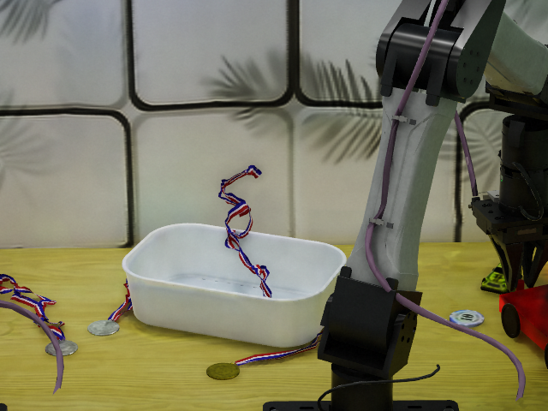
From the surface at (442,294) to the gold medal at (230,371) it is 1.0ft.
The surface at (442,294) has a depth from the camera of 7.6ft.
The gold medal at (230,371) sits 7.1ft from the camera.
The distance of the surface at (398,294) from the surface at (295,385) is about 0.8ft.
Out of the surface at (291,262) and the surface at (398,294), the one further from the camera is the surface at (291,262).
The camera's distance to the surface at (295,385) comes out to 7.0ft.
The distance between the lens and the surface at (393,54) is 6.4ft.
Measured from the camera, the surface at (86,263) is 7.9ft away.
